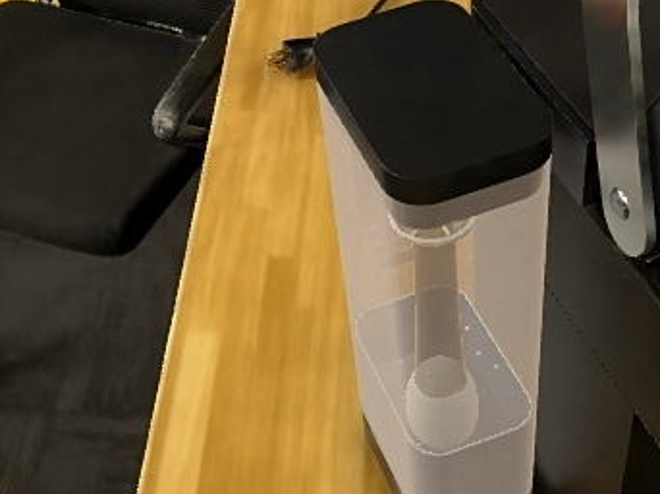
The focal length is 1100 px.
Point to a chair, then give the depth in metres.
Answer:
(29, 134), 1.384 metres

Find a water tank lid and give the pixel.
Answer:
(493, 124)

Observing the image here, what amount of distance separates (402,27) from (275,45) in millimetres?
553

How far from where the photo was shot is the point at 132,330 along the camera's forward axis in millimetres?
1816

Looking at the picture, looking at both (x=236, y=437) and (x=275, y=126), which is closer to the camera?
(x=236, y=437)

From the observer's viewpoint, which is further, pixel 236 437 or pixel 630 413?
pixel 236 437

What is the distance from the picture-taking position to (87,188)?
4.284 feet

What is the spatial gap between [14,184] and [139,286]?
57.9 centimetres

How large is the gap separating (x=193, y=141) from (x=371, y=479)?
0.625m

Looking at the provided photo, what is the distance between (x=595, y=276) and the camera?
48.4cm

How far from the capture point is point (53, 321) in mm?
1850

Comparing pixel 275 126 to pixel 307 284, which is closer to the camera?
pixel 307 284

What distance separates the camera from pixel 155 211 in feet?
4.332

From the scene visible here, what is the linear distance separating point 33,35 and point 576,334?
1.195 m

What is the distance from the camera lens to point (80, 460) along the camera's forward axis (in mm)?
1642

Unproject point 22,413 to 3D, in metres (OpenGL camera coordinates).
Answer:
(-0.484, -0.262, -1.716)

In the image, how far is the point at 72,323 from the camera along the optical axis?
1842 mm

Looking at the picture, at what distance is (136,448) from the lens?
1647mm

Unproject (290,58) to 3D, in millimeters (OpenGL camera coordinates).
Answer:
(-36, 171, -1013)
